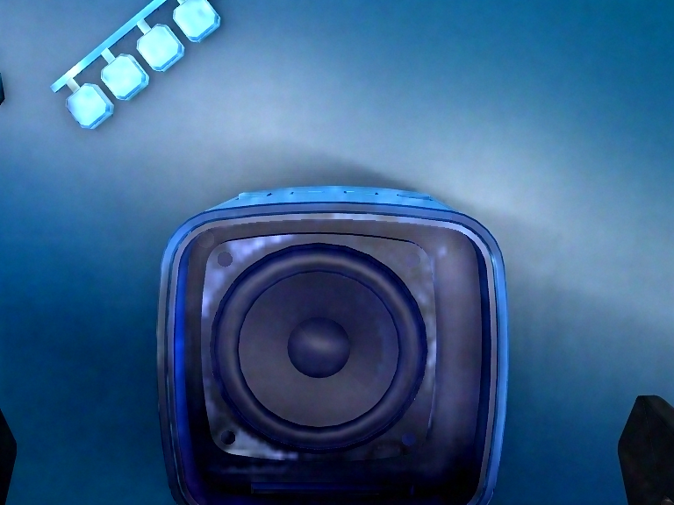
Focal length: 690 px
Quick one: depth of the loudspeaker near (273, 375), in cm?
15 cm

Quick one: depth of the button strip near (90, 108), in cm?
20 cm

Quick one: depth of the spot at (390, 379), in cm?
15 cm

